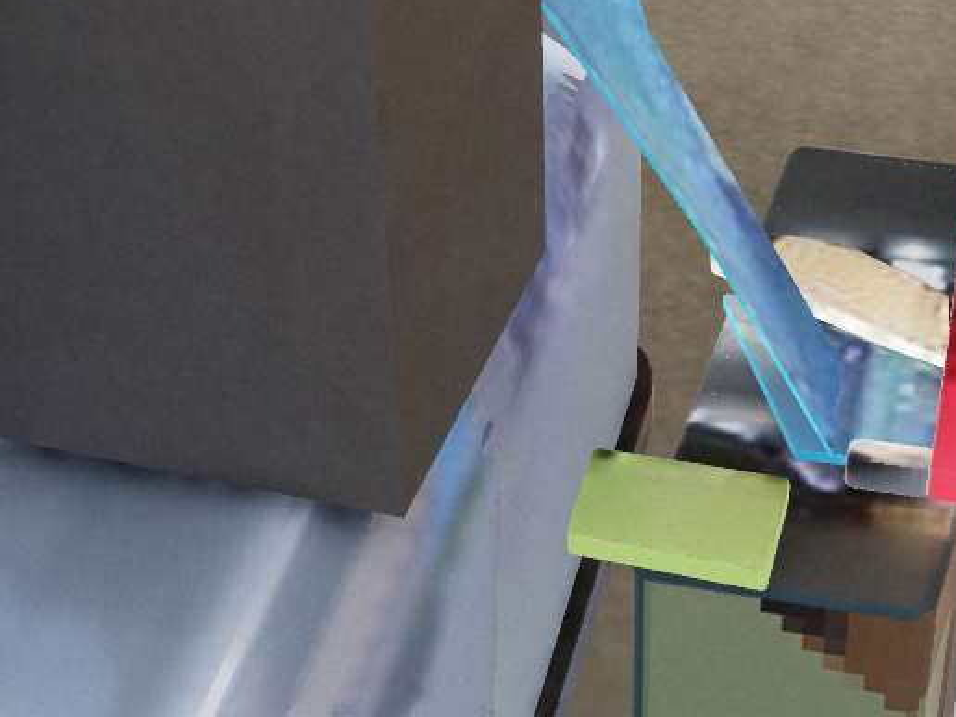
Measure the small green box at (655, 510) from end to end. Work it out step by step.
True size ≈ 6.9 cm
Endpoints: (578, 496), (779, 535)
Size in the image = √((779 − 578)² + (535 − 496)²) = 205 px
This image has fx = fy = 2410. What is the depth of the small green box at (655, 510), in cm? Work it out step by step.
Depth = focal length × true size ÷ size in the image = 2410 × 6.9 ÷ 205 = 81.1 cm
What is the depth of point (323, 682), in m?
0.676
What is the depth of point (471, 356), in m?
0.745
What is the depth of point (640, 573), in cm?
80.2
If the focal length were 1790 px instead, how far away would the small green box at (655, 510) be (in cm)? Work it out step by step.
Depth = focal length × true size ÷ size in the image = 1790 × 6.9 ÷ 205 = 60.2 cm
